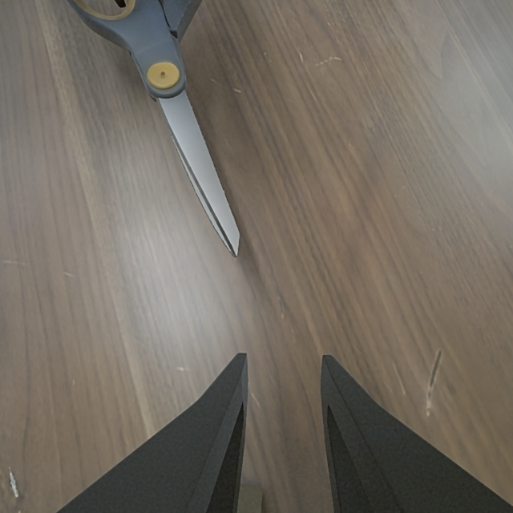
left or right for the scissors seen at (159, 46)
Left, as far as I can tell.
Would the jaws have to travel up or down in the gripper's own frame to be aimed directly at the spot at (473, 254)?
To aim directly at the spot at (473, 254), the end effector must shift, in its own frame, down.
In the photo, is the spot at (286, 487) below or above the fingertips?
In the photo, the spot at (286, 487) is below the fingertips.
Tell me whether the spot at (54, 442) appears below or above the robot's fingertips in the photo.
The spot at (54, 442) appears below the robot's fingertips in the photo.
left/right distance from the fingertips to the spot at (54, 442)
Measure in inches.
Probably 4.8 in left.
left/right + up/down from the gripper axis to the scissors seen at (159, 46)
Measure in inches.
In the tool frame, pointing the fingers straight at the scissors seen at (159, 46) calls for a shift of 2.5 in left and 4.0 in up.
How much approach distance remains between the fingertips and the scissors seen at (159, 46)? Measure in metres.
The scissors seen at (159, 46) is 0.109 m ahead.
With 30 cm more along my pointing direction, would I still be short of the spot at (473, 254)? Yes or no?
No.
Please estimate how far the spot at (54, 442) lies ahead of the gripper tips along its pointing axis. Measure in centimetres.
Something like 3.8 cm.
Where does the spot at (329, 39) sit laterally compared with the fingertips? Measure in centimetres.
3.3 cm right to line up with the spot at (329, 39).
